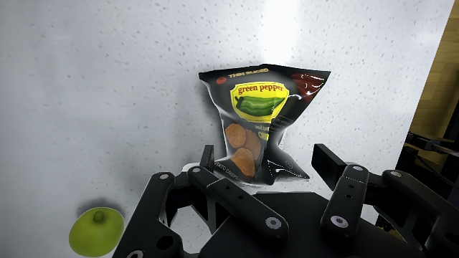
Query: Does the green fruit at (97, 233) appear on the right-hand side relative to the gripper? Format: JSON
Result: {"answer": false}
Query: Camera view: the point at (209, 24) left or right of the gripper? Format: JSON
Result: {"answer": "left"}
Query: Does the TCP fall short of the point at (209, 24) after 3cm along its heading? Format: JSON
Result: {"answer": true}
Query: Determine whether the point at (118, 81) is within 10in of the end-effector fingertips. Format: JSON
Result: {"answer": true}
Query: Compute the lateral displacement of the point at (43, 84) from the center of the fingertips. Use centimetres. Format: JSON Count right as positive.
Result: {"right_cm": -23.3}
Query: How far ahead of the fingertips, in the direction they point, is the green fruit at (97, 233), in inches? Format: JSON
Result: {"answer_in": 0.3}
